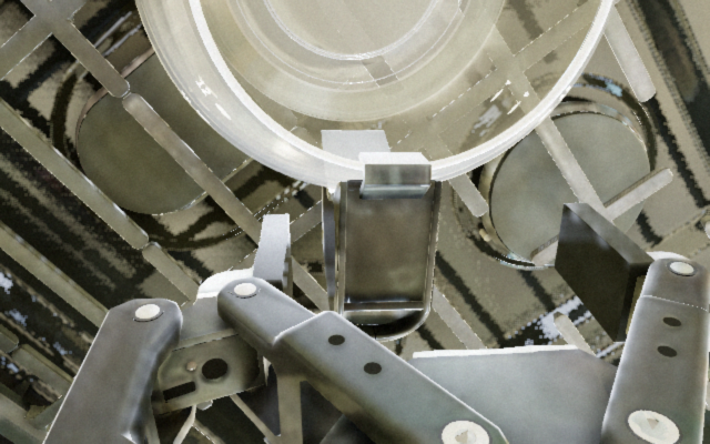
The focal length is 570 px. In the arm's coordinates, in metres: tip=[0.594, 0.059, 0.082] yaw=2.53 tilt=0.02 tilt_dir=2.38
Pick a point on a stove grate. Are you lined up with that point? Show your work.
Stove grate: pixel (19, 46)
Spot straight below the gripper: (416, 216)
Gap right in the picture ~ -0.158 m
Gap up in the picture ~ 0.039 m
Picture right, in the arm's axes = (cos(yaw), sin(yaw)) = (cos(2.53), sin(2.53)) = (-0.819, 0.574)
Picture up, in the arm's axes = (-sin(yaw), cos(yaw)) = (-0.574, -0.819)
Move = gap right * picture right + gap up * picture up = -0.158 * (-0.819, 0.574) + 0.039 * (-0.574, -0.819) = (0.107, -0.123) m
Target = tip + move = (0.594, 0.059) + (0.107, -0.123) = (0.701, -0.064) m
Distance to move = sqrt(0.107**2 + (-0.123)**2) = 0.163 m
Lined up (within 0.02 m)? 0.163 >= 0.02, so no
